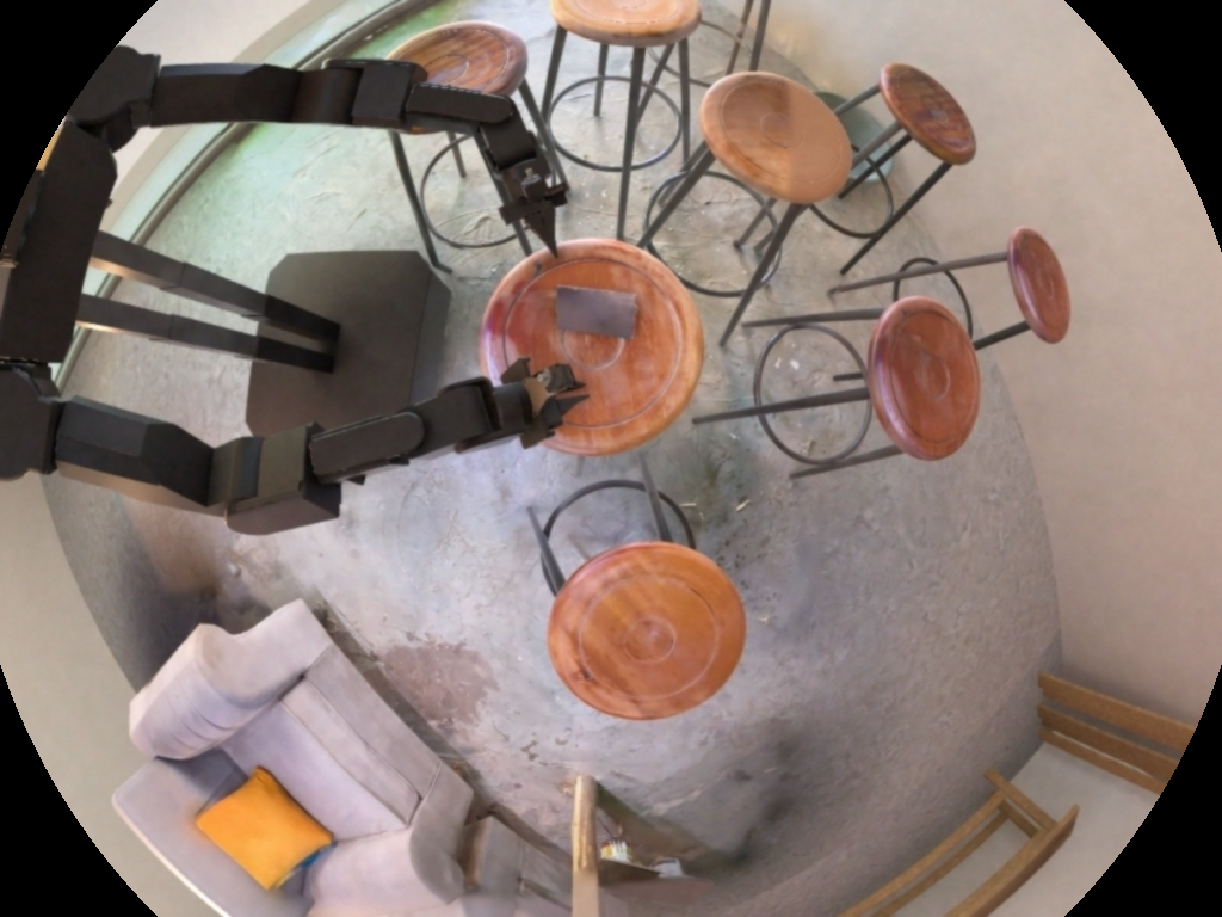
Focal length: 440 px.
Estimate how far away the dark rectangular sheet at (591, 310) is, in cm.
63.8
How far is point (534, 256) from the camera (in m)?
0.613
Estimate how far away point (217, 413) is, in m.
1.286
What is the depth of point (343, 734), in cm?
101.3
